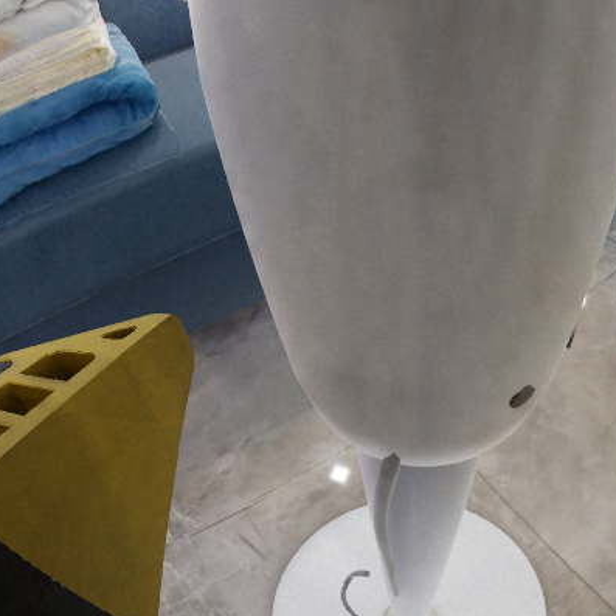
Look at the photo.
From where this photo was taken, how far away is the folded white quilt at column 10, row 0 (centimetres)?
about 48.2 cm
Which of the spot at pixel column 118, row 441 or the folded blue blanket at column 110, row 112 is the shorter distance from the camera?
the spot at pixel column 118, row 441
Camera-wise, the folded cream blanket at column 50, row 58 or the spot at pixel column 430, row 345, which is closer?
the spot at pixel column 430, row 345
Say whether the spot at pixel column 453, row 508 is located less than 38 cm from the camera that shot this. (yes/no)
yes
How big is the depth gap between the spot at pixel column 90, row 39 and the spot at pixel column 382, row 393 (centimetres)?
about 49.2 cm
